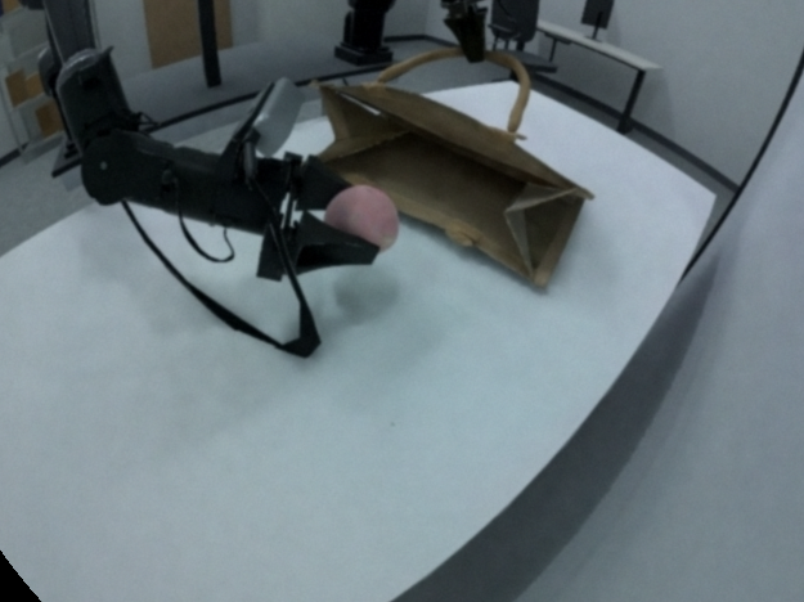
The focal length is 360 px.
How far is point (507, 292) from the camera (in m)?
0.381
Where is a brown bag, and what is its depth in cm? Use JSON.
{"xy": [456, 194], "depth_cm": 47.6}
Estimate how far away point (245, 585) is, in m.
0.149
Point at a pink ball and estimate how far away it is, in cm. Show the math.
Pixel: (360, 206)
Endpoints: (335, 196), (398, 233)
Size in pixels = √((398 - 335)² + (233 - 196)²) = 73 px
Real size ≈ 6.3 cm
Depth = focal length · real size / size in pixels = 360 · 6.3 / 73 = 31.1 cm
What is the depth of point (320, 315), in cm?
33.2
